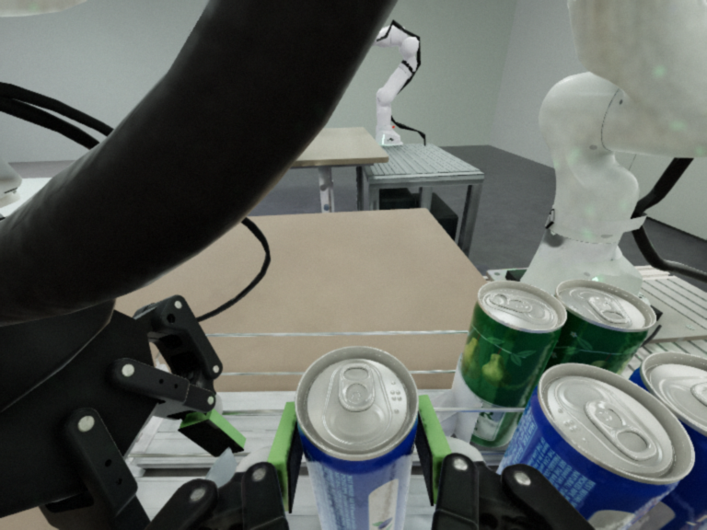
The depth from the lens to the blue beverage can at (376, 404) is 12.1 centimetres.
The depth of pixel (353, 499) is 11.7 centimetres.
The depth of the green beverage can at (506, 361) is 18.5 centimetres.
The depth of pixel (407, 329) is 37.1 centimetres.
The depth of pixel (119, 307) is 42.3 centimetres.
